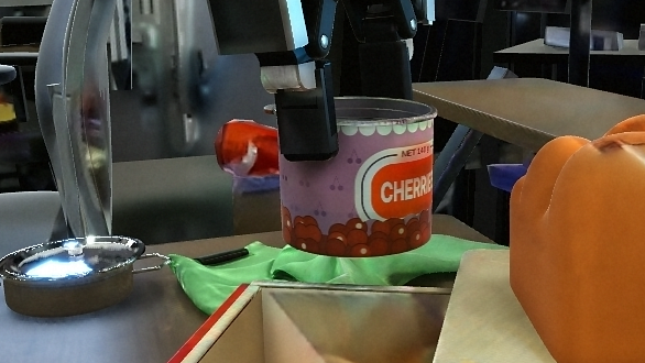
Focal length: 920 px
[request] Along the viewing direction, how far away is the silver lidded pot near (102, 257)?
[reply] 672 millimeters
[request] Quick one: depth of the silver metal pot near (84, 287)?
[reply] 644 millimeters
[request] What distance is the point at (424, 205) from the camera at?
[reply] 368 millimeters
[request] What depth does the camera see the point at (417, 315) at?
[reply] 391 millimeters
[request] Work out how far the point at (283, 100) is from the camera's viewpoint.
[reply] 345 millimeters
